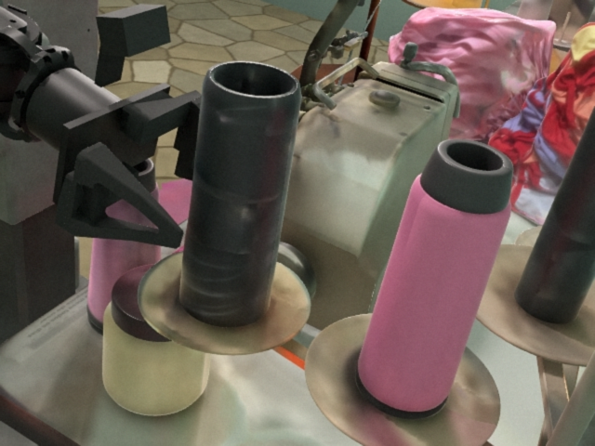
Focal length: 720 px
Taking the black thread cone at pixel 239,250 as the reference, the cream jar at pixel 154,387 is farther away by 12.1 centimeters.
Taking the pink cone at pixel 455,282 as the reference, the point at 40,125 is farther away by 12.2 centimeters.
Taking the point at 294,268 as the reference, the point at 560,178 is farther away by 29.9 centimeters.
